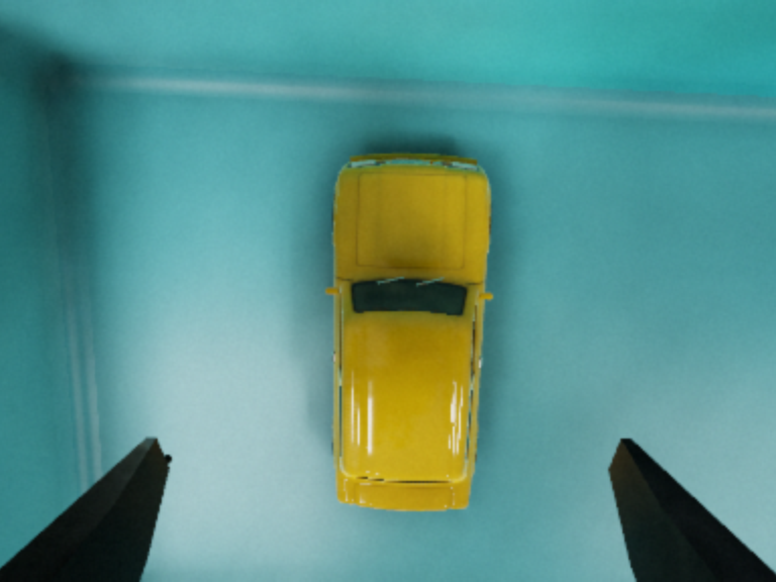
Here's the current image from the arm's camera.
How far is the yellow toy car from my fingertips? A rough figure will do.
Something like 0.04 metres.
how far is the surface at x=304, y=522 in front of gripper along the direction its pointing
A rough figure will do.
Still 0.04 metres.
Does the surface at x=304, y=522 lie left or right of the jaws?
Hmm, left.
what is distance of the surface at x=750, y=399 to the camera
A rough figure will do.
It's about 0.17 metres away.
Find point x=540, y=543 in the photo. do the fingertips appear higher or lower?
The fingertips are higher in the photo.
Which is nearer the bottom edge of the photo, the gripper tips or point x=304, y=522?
Point x=304, y=522 is closer to the bottom edge than the gripper tips.
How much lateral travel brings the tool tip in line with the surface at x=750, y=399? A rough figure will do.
About 0.12 metres to the right.
